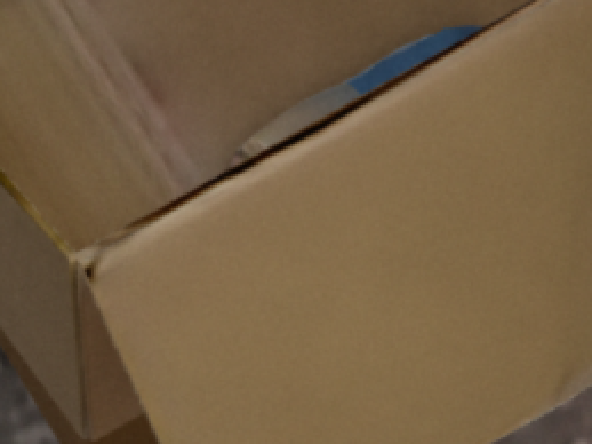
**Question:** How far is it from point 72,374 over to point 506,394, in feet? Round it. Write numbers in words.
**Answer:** One foot.

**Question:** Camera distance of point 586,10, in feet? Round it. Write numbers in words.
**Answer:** Seven feet.

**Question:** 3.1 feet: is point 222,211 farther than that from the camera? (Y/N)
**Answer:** Y.

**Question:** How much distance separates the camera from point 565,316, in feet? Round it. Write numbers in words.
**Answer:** Eight feet.

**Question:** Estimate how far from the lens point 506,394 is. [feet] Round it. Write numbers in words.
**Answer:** Eight feet.

